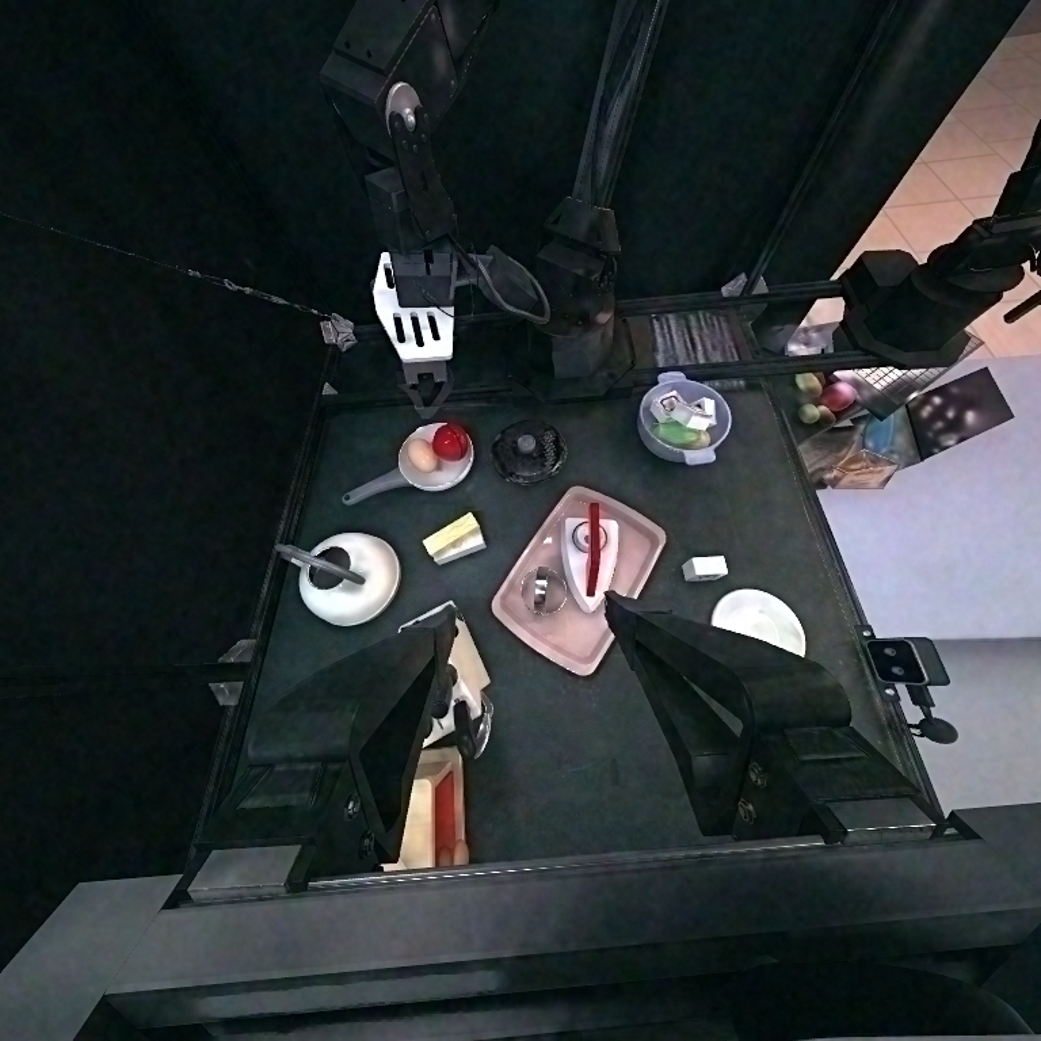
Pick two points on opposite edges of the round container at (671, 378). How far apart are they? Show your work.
True size: about 11.9 cm
Edges: (642, 400), (722, 440)
Apparent size = sqrt((722 - 642)^2 + (440 - 400)^2) = 89 px
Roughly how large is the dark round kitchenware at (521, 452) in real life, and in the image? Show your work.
True size: about 11.5 cm
Edges: (490, 452), (566, 452)
Apparent size = 566 - 490 = 76 px
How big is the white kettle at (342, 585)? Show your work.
True size: about 11.6 cm
Edges: (334, 535), (349, 626)
Apparent size = sqrt((349 - 334)^2 + (626 - 535)^2) = 92 px
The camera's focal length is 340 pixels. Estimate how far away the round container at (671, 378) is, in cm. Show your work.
Depth = focal length * true size / apparent size = 340 * 11.9 / 89 = 45.5 cm
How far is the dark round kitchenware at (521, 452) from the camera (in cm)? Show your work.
Depth = focal length * true size / apparent size = 340 * 11.5 / 76 = 51.4 cm
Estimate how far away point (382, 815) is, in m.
0.086
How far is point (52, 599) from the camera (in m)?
0.271
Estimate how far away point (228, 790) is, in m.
0.381
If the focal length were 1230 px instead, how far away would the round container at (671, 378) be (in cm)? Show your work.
Depth = focal length * true size / apparent size = 1230 * 11.9 / 89 = 164.5 cm
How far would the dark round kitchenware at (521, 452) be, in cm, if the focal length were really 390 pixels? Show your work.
Depth = focal length * true size / apparent size = 390 * 11.5 / 76 = 59.0 cm
